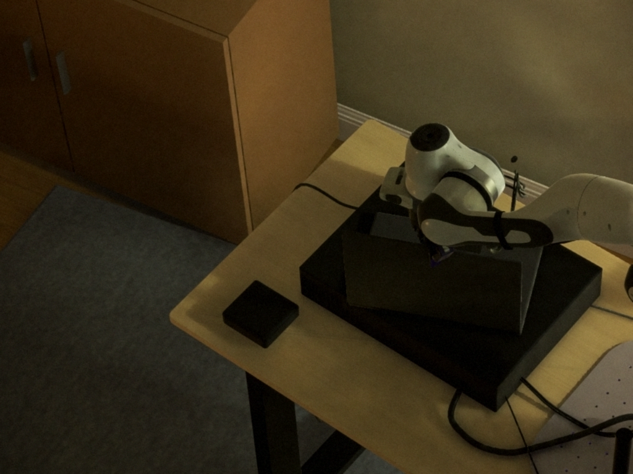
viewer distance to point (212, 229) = 5.8 metres
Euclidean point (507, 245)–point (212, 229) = 2.1 metres
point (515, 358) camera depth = 4.3 metres
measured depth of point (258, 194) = 5.7 metres
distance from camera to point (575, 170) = 5.6 metres
